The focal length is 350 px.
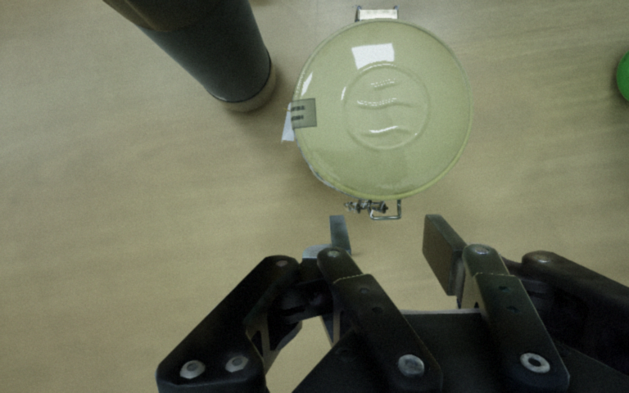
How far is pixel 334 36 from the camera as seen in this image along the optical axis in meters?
0.174

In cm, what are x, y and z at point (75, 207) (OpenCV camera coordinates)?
(-23.8, 1.1, 34.5)

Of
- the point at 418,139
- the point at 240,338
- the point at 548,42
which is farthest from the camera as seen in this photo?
the point at 548,42

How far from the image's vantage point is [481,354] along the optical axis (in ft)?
0.269

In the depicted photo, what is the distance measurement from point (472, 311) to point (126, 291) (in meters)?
0.347

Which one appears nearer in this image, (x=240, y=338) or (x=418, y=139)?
(x=240, y=338)

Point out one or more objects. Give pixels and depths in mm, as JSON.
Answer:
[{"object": "olive yellow canister", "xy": [390, 74], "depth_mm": 171}, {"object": "black tumbler", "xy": [235, 83], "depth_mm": 259}]

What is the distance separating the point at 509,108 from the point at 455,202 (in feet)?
0.348

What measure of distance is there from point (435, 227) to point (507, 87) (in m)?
0.261

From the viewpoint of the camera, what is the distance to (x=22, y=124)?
0.343m

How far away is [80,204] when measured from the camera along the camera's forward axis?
345 mm

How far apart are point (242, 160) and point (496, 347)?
11.67 inches

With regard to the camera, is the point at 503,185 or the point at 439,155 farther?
the point at 503,185

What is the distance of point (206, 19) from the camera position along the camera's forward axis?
6.64 inches

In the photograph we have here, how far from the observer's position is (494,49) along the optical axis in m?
0.339

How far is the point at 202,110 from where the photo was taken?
0.342 m

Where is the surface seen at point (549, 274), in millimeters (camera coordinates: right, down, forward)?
(76, 25, 112)

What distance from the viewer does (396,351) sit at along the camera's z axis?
7.5 cm
